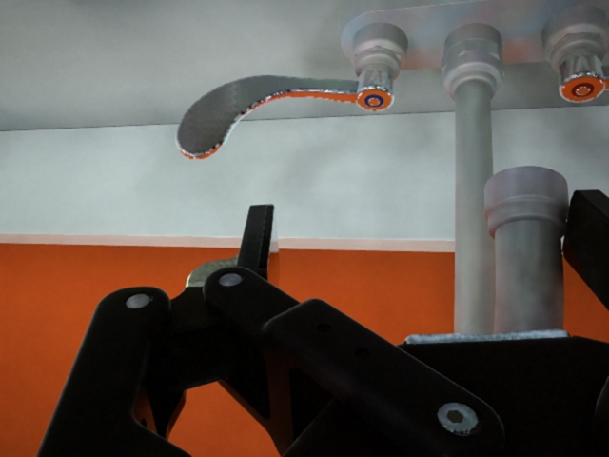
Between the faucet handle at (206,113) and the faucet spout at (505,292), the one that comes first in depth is the faucet spout.
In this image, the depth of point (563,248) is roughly 163 millimetres.
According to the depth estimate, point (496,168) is 369 millimetres from the camera.
